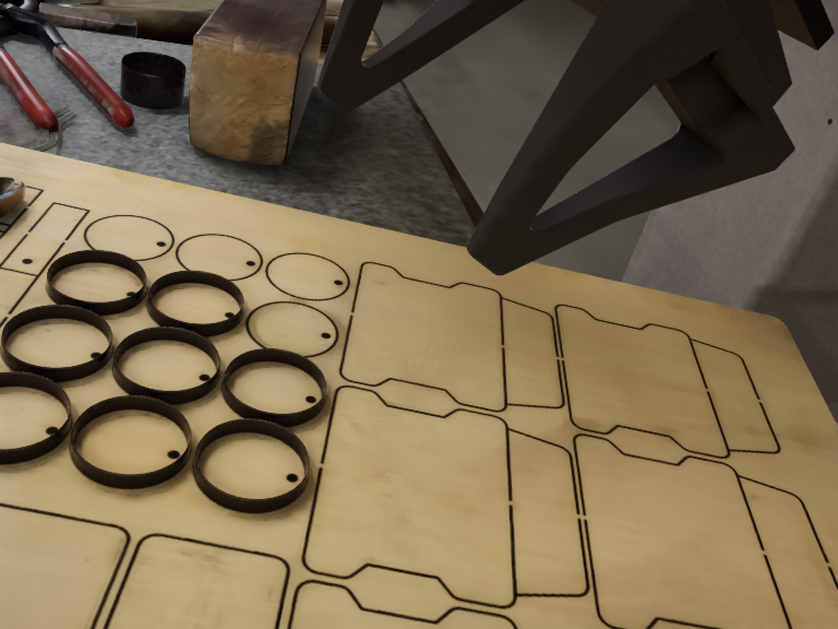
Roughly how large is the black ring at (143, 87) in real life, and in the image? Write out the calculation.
Real span ~ 4.2 cm
Edge pixels: (121, 78), (185, 83)
Span in pixels = sqrt((185 - 121)**2 + (83 - 78)**2) = 64 px
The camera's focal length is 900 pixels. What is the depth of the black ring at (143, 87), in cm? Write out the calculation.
Depth = focal length * real span / span in pixels = 900 * 4.2 / 64 = 59.1 cm
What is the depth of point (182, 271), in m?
0.426
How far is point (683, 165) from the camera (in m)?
0.222
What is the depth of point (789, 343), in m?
0.515
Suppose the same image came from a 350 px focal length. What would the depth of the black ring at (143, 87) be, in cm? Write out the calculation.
Depth = focal length * real span / span in pixels = 350 * 4.2 / 64 = 23.0 cm
